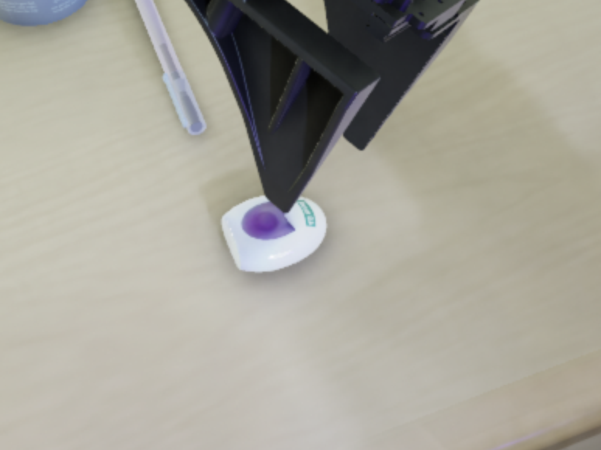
Relative to the camera, the thin pen seen at (151,13) sits at a depth of 21.3 inches.
Measured from the camera, the farther of the point at (204,376) and the point at (16,151) is the point at (16,151).
Measured point to point, the thin pen seen at (151,13) and the point at (584,128) are 10.1 inches apart.
In terms of distance to the camera, between the point at (584,128) and the point at (258,368) the larger belongs to the point at (584,128).
From where the picture was taken, the point at (534,301) is about 17.7 inches away.
Of the point at (218,103) and the point at (294,430), the camera is farther from the point at (218,103).
